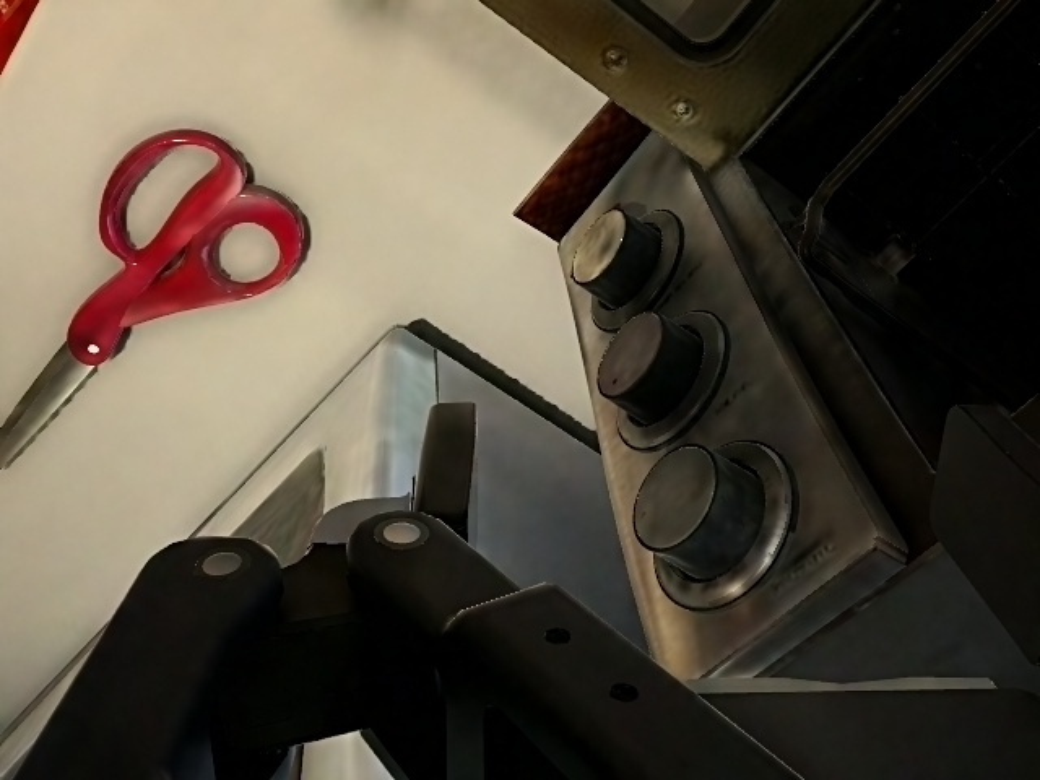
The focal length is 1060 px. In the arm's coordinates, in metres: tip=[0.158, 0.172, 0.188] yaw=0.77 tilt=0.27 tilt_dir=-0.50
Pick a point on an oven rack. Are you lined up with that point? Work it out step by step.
Oven rack: pixel (813, 226)
Where the gripper would land: (545, 17)
Gap right in the image ~ 0.063 m
Gap up in the image ~ -0.026 m
Image right, in the arm's axes = (cos(yaw), sin(yaw)) = (cos(0.77), sin(0.77)) = (0.718, 0.696)
Image up, in the arm's axes = (-sin(yaw), cos(yaw)) = (-0.696, 0.718)
Move = gap right * image right + gap up * image up = 0.063 * (0.718, 0.696) + (-0.026) * (-0.696, 0.718) = (0.063, 0.025) m
New position = tip + move = (0.158, 0.172) + (0.063, 0.025) = (0.221, 0.197) m
Length of the move = sqrt(0.063**2 + 0.025**2) = 0.068 m
Lined up (within 0.02 m)? 0.068 >= 0.02, so no
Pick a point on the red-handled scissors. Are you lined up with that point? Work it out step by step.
Red-handled scissors: pixel (137, 283)
Where the gripper would land: (545, 17)
Gap right in the image ~ -0.160 m
Gap up in the image ~ -0.126 m
Image right, in the arm's axes = (cos(yaw), sin(yaw)) = (cos(0.77), sin(0.77)) = (0.718, 0.696)
Image up, in the arm's axes = (-sin(yaw), cos(yaw)) = (-0.696, 0.718)
Move = gap right * image right + gap up * image up = -0.160 * (0.718, 0.696) + (-0.126) * (-0.696, 0.718) = (-0.027, -0.202) m
New position = tip + move = (0.158, 0.172) + (-0.027, -0.202) = (0.131, -0.030) m
Length of the move = sqrt((-0.027)**2 + (-0.202)**2) = 0.204 m
Lined up (within 0.02 m)? 0.204 >= 0.02, so no
